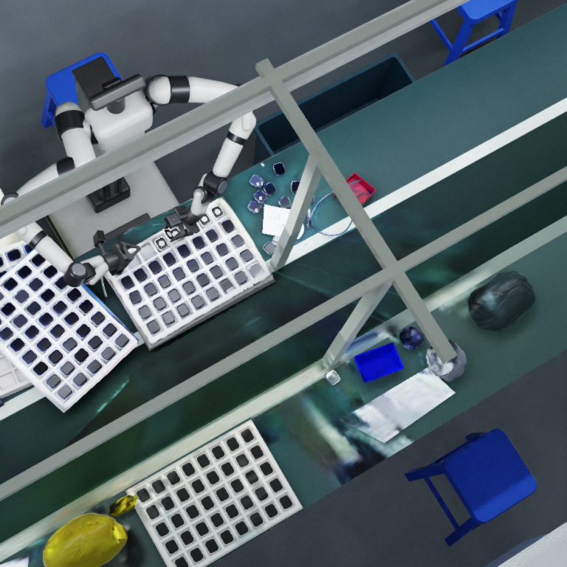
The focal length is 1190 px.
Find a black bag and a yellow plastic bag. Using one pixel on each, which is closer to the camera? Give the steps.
Black bag: pixel (497, 294), depth ≈ 410.0 cm
Yellow plastic bag: pixel (92, 536), depth ≈ 365.9 cm
Depths: 365.9 < 410.0
Closer: yellow plastic bag
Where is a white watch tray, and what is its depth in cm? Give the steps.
Pixel: (144, 255)
Edges: (124, 307), (249, 235)
Size in the image = √((249 - 124)² + (307 - 235)²) = 144 px
Actual size ≈ 49.7 cm
Distance = focal length × actual size / size in the image = 1190 × 49.7 / 144 = 410.7 cm
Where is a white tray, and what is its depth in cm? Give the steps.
Pixel: (71, 401)
Edges: (14, 366), (87, 293)
Size in the image = √((87 - 14)² + (366 - 293)²) = 103 px
Actual size ≈ 33.7 cm
Distance = focal length × actual size / size in the image = 1190 × 33.7 / 103 = 389.3 cm
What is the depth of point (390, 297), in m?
4.15
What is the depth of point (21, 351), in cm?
387.0
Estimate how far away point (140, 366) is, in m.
3.98
